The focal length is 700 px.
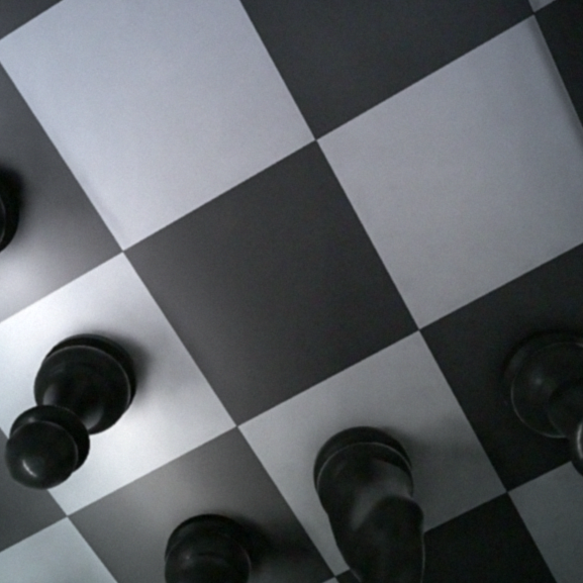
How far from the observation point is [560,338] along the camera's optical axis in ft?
0.29

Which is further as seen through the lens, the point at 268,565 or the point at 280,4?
the point at 268,565

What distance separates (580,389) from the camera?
0.260ft

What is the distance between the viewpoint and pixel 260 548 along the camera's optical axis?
0.10 metres

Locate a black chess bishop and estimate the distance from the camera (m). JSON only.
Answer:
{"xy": [536, 384], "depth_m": 0.084}

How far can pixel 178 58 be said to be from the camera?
80mm

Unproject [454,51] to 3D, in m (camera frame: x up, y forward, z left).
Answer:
(0.028, 0.081, -0.019)

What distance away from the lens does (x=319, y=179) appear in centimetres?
8.4

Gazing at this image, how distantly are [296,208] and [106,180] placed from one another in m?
0.02

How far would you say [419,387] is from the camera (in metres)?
0.09

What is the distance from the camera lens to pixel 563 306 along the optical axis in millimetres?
89

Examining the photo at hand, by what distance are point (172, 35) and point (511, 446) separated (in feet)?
0.22

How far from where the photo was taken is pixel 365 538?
0.08m

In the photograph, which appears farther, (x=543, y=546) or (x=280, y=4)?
(x=543, y=546)

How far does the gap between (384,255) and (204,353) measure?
0.03 m

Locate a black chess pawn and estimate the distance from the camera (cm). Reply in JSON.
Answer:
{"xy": [56, 443], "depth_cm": 6.9}

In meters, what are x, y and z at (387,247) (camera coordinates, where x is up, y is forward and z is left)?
(0.006, 0.087, -0.012)
